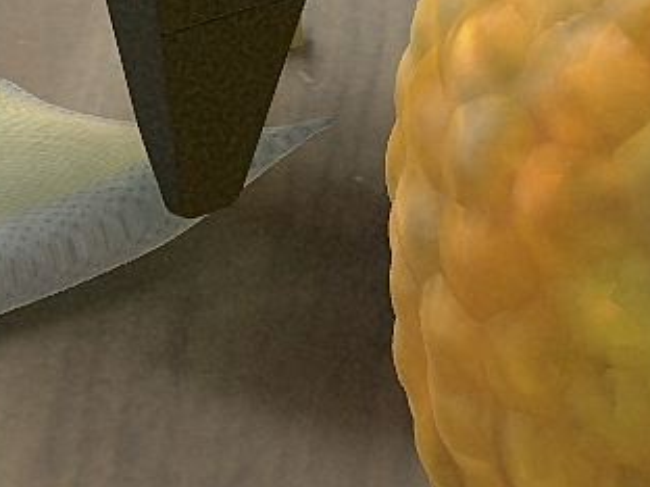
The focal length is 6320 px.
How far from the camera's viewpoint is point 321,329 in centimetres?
88.0

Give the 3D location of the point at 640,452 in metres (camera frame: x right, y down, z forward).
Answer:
(0.037, 0.024, 0.736)

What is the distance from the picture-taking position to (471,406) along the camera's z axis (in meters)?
0.75

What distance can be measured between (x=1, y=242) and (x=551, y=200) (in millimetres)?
166

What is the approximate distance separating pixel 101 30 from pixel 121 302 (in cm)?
13.0

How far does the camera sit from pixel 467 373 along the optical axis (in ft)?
2.45

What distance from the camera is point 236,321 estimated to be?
2.901 feet

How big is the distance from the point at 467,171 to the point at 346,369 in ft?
0.43

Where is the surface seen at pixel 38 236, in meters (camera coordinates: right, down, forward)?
(-0.040, -0.001, 0.883)

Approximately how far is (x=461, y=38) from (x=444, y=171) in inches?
0.64

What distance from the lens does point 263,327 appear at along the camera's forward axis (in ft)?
2.89

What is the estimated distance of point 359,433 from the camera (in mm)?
841

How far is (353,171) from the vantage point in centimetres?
94.4

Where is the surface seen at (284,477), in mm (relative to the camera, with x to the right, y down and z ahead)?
(-5, 31, 827)

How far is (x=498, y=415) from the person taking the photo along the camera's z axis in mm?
747

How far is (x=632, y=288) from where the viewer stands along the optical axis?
728 millimetres
